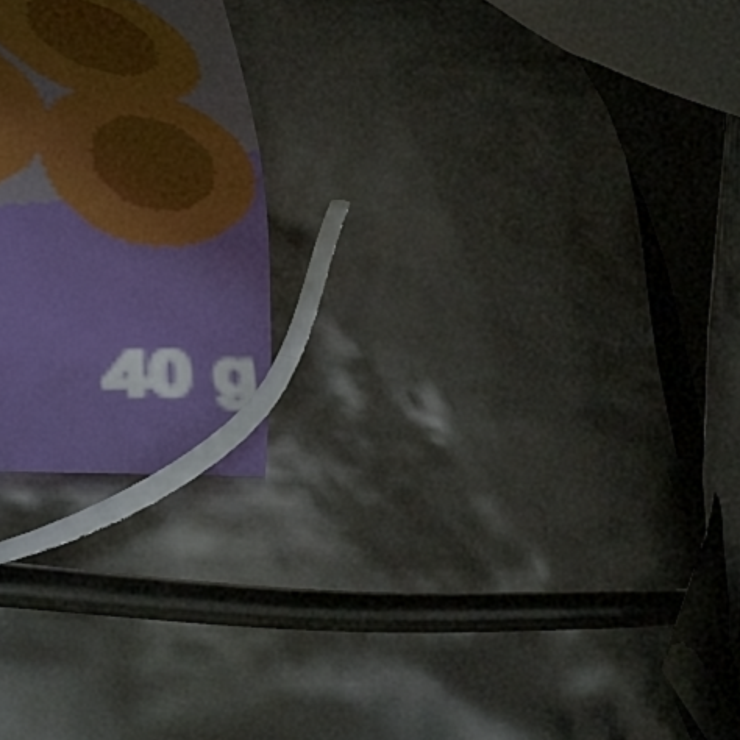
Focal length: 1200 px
Q: How far away from the viewer does the point at 372,384 sit?
A: 21.0 cm
Q: distance camera the point at 648,622
A: 19.0 cm
Q: Range to the point at 236,594?
A: 16.4 cm
Q: Tell me if the point at 228,650 is farther away than the point at 531,433. Reply YES or NO.
A: NO
Q: What depth does the camera see the point at 200,609 at?
A: 16.0 cm
Q: Tell me the distance from the viewpoint to the point at 192,537.
A: 16.8 cm
Q: what is distance between the point at 200,609 and the point at 372,384
A: 6.2 cm
